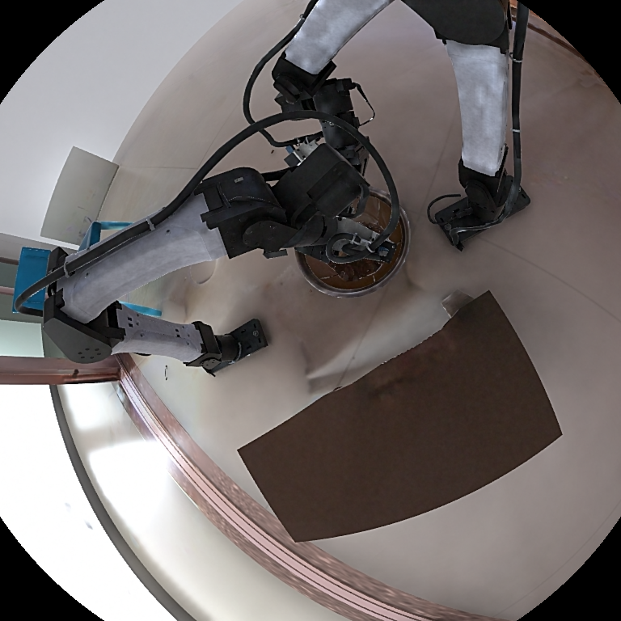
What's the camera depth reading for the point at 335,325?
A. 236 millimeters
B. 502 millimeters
B

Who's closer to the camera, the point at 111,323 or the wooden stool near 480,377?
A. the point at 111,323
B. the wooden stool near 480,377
B

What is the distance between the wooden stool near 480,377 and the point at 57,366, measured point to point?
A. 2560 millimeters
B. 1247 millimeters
B

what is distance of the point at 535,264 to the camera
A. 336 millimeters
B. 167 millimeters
A

